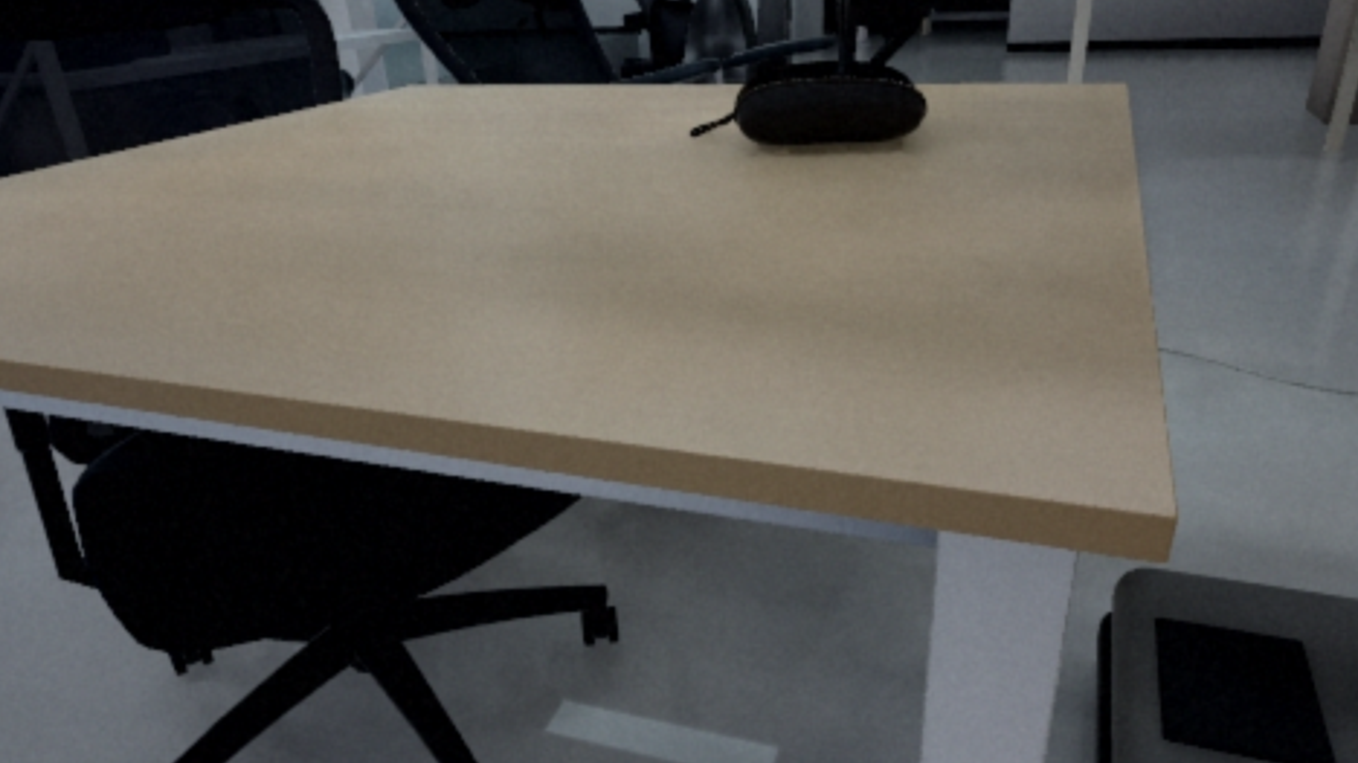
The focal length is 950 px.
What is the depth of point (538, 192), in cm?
74.1
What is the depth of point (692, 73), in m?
1.44
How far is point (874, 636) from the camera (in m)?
1.41
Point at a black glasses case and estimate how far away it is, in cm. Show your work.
Location: (805, 120)
Edges: (734, 107), (925, 97)
Size in pixels = sqrt((925 - 734)^2 + (107 - 97)^2) = 191 px
True size: about 16.3 cm
Distance from the camera = focal length * true size / size in pixels = 950 * 16.3 / 191 = 81.1 cm
